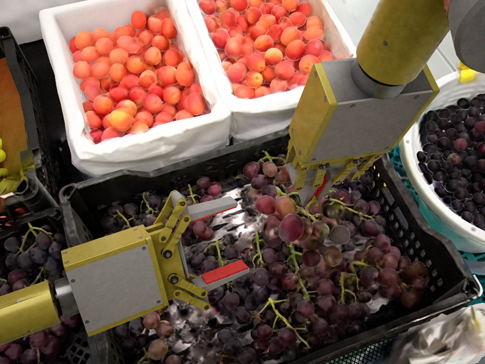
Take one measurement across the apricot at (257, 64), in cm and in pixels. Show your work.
Physical span ~ 3.8 cm
Opposite edges: (249, 56), (262, 70)
Apparent span = sqrt((262 - 249)**2 + (70 - 56)**2) = 19 px
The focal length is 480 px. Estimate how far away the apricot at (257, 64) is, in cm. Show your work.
Depth = focal length * physical span / apparent span = 480 * 3.8 / 19 = 96.0 cm
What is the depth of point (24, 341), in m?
0.75
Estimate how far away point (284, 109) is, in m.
0.89
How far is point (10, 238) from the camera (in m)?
0.79
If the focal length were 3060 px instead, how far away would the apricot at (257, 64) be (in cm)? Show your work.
Depth = focal length * physical span / apparent span = 3060 * 3.8 / 19 = 612.0 cm
